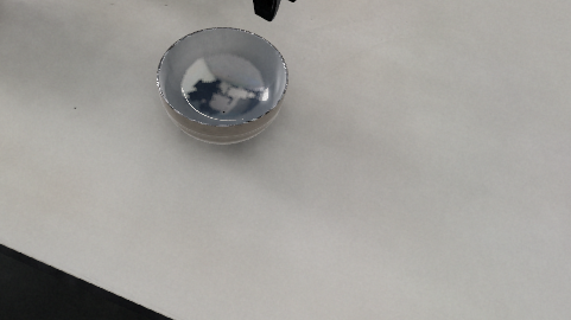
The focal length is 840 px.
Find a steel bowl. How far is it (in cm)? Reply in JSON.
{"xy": [251, 87], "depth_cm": 95.5}
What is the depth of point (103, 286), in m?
0.834
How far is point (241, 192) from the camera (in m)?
0.898
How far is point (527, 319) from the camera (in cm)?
81.8
